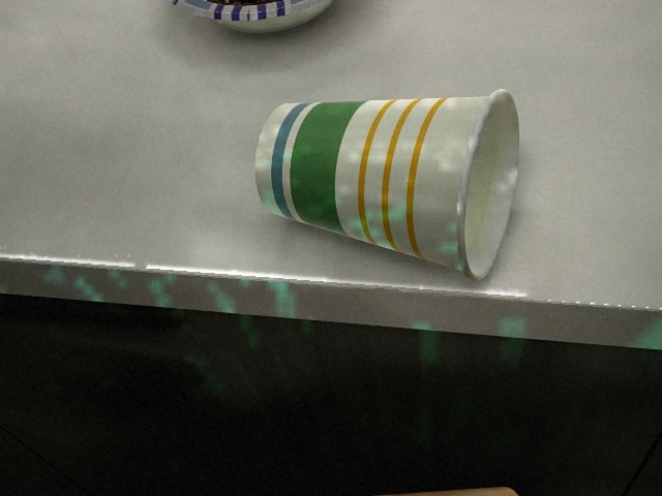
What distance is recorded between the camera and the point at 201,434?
63.5 cm

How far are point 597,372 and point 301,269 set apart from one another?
18.5 cm

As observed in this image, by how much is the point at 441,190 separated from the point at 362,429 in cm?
29.9

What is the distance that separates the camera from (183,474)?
29.51 inches

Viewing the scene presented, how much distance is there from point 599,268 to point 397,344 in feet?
0.424

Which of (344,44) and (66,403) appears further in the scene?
(66,403)

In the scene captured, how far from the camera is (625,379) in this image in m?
0.424

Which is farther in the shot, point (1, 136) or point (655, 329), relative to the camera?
point (1, 136)

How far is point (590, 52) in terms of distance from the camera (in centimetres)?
44.9

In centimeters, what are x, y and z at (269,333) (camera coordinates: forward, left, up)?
(45.3, 3.8, -5.3)

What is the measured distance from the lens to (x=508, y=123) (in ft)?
1.185

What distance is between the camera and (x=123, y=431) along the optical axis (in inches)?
26.15

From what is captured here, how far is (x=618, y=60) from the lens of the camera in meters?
0.441

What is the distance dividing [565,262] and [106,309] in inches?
10.97

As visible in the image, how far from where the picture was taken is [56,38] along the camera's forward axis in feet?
1.730

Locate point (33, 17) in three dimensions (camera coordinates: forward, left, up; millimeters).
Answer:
(546, 220, 171)

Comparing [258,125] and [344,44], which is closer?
[258,125]

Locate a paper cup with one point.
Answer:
(461, 184)
